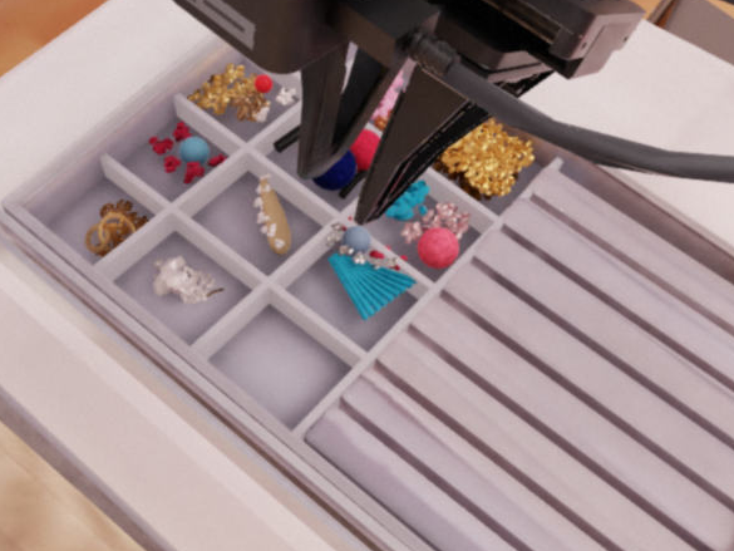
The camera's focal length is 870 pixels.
Now find how far the point at (x=566, y=252) is from the white flower earring at (x=173, y=274). Roughly is fine. Use a full sentence.
Answer:
The Euclidean distance from the white flower earring at (x=173, y=274) to the point at (x=566, y=252) measures 17 centimetres.
What's the z-distance of the white flower earring at (x=173, y=274) from the camera? Roughly is fine. Use a full sentence.
Answer:
The depth at the white flower earring at (x=173, y=274) is 37 centimetres.
Tell me if the point at (x=654, y=409) is nearer to the camera than 80 centimetres. Return a boolean.
Answer:
true
Find the depth of the point at (x=183, y=149). Roughly is fine. Use a full sentence.
Answer:
Measured from the camera, the point at (x=183, y=149) is 39 centimetres away.
What's the camera depth reading for the point at (x=375, y=367)? Roughly is fine. Use a full sentence.
Answer:
As far as I can tell, the point at (x=375, y=367) is 35 centimetres from the camera.
